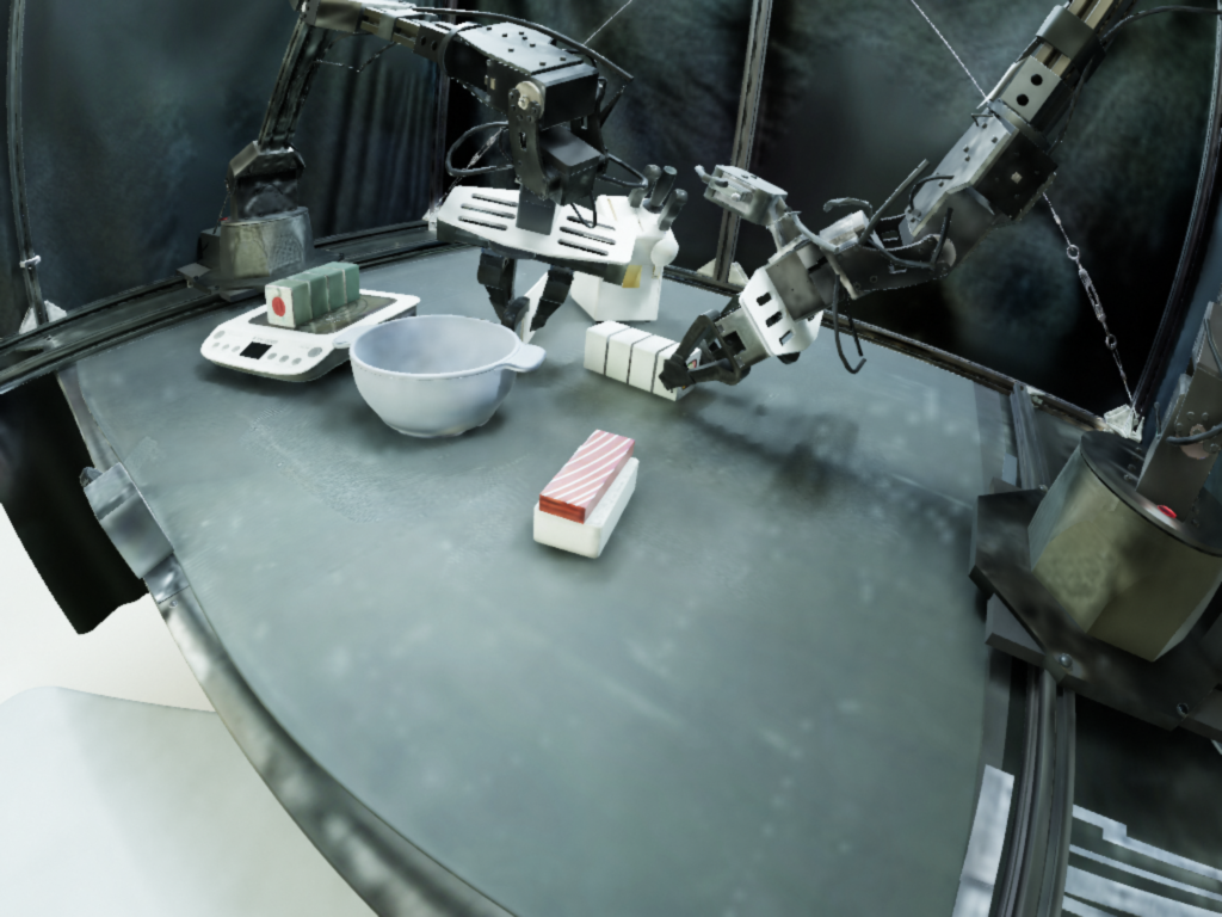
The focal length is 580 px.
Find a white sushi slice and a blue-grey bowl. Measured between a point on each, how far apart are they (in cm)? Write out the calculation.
White sushi slice: at (650, 354), depth ≈ 45.6 cm
Blue-grey bowl: at (427, 354), depth ≈ 43.9 cm
Difference across the image ≈ 17.7 cm
Depth difference = 45.6 - 43.9 = 1.7 cm
Straight-line distance = √(difference across the image² + depth difference²) = √(17.7² + 1.7²) = 17.8 cm
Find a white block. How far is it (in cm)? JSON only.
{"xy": [598, 525], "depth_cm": 28.4}
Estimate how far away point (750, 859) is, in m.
0.17
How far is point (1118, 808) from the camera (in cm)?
16.2
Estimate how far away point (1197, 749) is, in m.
0.18
